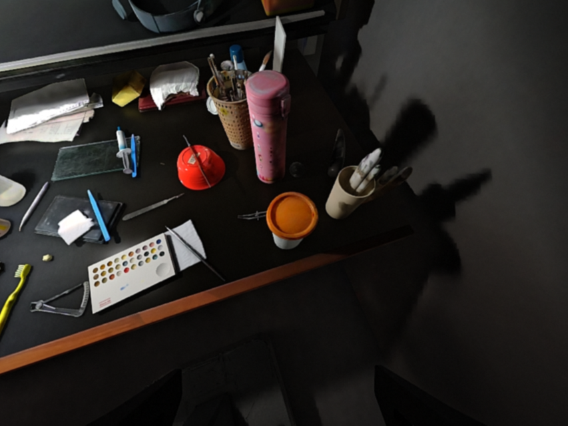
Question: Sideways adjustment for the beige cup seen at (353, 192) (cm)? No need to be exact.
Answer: Right by 14 cm

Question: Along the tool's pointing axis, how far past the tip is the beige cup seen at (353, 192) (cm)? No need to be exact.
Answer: Roughly 28 cm

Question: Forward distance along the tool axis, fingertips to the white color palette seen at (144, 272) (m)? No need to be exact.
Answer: Roughly 0.29 m

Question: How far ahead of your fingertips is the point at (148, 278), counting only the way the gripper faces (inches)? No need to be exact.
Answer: Roughly 11 in

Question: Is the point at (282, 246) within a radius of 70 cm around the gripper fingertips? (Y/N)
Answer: Y

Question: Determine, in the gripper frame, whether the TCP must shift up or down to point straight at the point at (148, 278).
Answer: Down

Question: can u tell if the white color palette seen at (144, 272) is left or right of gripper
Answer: Left

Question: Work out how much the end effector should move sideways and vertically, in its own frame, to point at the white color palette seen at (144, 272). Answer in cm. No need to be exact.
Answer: Left by 25 cm, down by 5 cm

